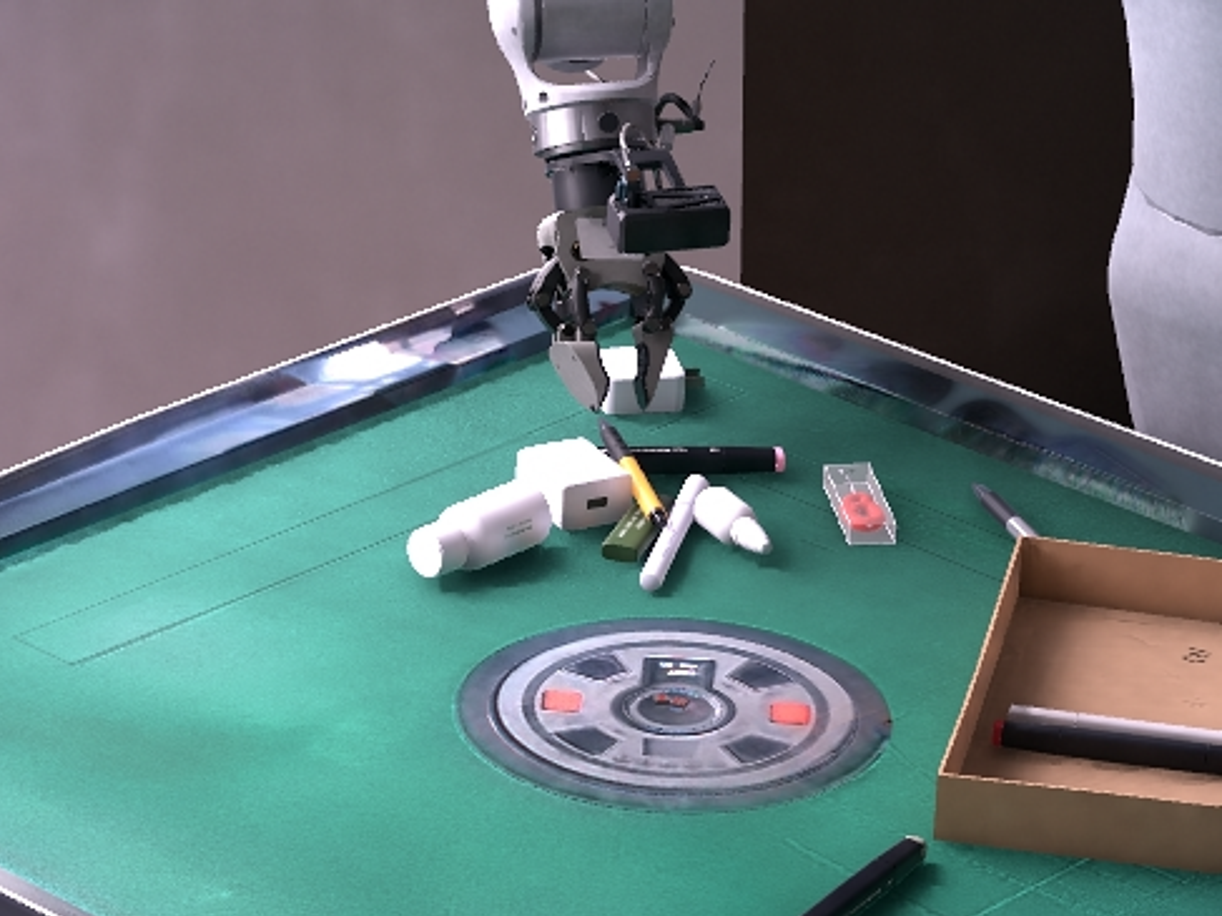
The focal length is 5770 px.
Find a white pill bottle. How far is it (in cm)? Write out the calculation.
Location: (478, 518)
Edges: (466, 501), (492, 561)
Apparent span = √((492 - 466)² + (561 - 501)²) = 65 px
Actual span ≈ 3.8 cm
Distance = focal length × actual span / apparent span = 5770 × 3.8 / 65 = 337.3 cm
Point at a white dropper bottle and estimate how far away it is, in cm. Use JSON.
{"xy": [708, 510], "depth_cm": 341.3}
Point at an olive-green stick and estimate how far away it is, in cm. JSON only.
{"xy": [633, 525], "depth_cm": 340.9}
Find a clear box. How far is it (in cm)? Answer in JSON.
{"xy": [876, 520], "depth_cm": 342.0}
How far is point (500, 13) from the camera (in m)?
3.479
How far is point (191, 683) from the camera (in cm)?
322.9
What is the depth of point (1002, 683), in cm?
324.8
